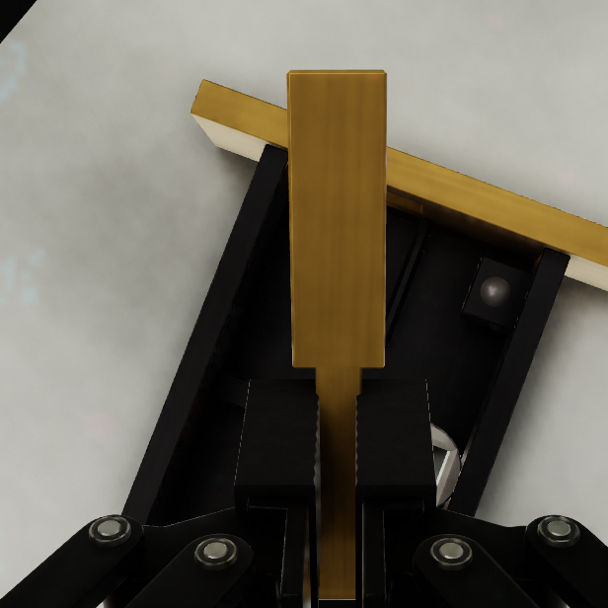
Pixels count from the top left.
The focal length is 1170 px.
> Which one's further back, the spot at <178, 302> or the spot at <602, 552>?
the spot at <178, 302>
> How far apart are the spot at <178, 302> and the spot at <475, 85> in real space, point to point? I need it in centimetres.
6.7 cm
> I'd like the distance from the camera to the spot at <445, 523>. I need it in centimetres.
11.3 cm
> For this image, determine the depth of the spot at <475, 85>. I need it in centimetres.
21.1 cm
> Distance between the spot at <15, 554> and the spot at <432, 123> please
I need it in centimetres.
10.7 cm
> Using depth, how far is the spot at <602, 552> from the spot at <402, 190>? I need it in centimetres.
9.1 cm
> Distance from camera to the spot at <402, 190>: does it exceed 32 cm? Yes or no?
no
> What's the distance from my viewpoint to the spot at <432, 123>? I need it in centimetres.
21.1 cm
